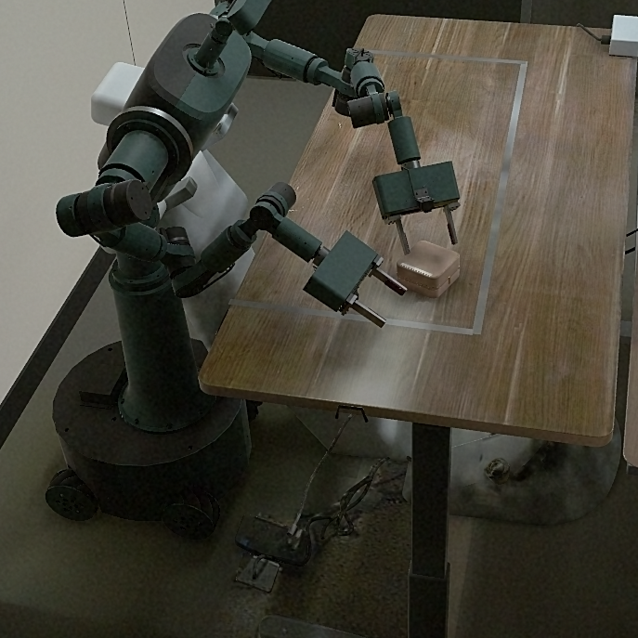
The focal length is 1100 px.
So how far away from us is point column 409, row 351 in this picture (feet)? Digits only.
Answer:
6.6
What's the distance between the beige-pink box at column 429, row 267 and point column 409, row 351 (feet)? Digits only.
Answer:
0.6
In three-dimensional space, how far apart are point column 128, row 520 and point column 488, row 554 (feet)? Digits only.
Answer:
3.0
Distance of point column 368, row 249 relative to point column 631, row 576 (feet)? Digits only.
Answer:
3.8
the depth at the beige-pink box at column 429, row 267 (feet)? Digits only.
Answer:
6.9
